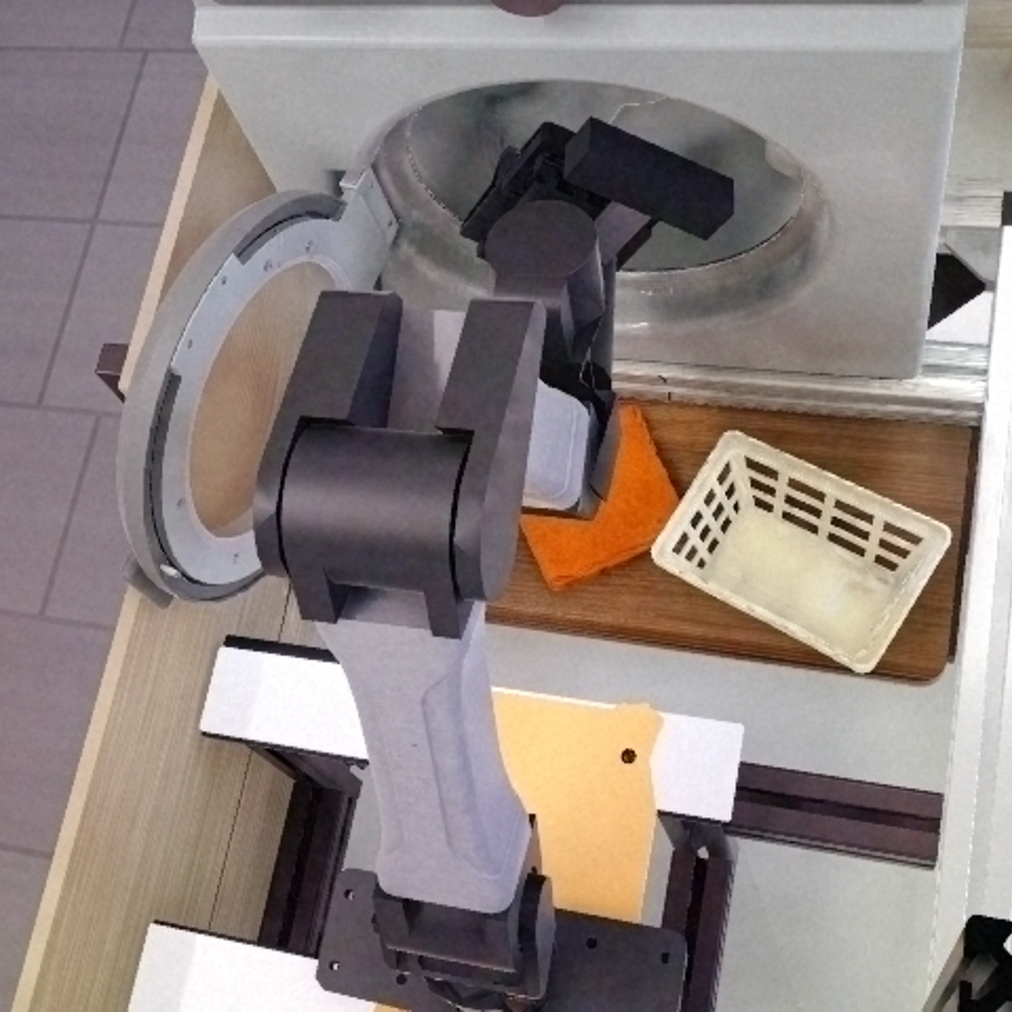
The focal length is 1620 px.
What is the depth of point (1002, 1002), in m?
0.566
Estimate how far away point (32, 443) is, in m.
2.298
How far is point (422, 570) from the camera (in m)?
0.600
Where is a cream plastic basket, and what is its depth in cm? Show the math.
Position in the image: (859, 591)
Endpoints: (690, 487), (912, 604)
Span in the image = √((912 − 690)² + (604 − 487)²) = 251 px
Physical span ≈ 15.0 cm
Distance from the camera = focal length × physical span ÷ span in the image = 1620 × 15.0 ÷ 251 = 96.8 cm
